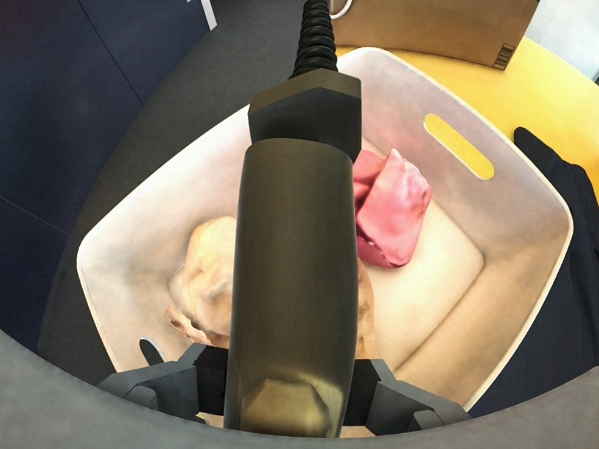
Does the surface at (297, 149) appear closer to the camera than the surface at (439, 235) in this picture?
yes

distance from camera to the surface at (539, 157)? (Unit: centimeters) Reply in plain English.
Looks like 32.2 centimeters.

How far from the surface at (429, 334) is the surface at (424, 189)? (Unit: centimeters) Reply in plain English.
Best guess: 17.4 centimeters.

The surface at (64, 112) to the surface at (483, 324), how far? (Unit: centimeters) Reply in plain English.
That's roughly 183.5 centimeters.

Seen from the camera, which is farther off, the surface at (483, 324) or the surface at (64, 112)? Reply in plain English.
The surface at (64, 112) is the farther one.

Please determine how far apart the surface at (539, 157) and the surface at (297, 149) are. (Unit: centimeters) Reply in plain English.
That's roughly 50.5 centimeters.

Under 50 centimeters from the camera, the surface at (424, 189)?
yes

Depth reading at the surface at (429, 334)? (Unit: centimeters) Reply in plain English.
It's 27.9 centimeters away.

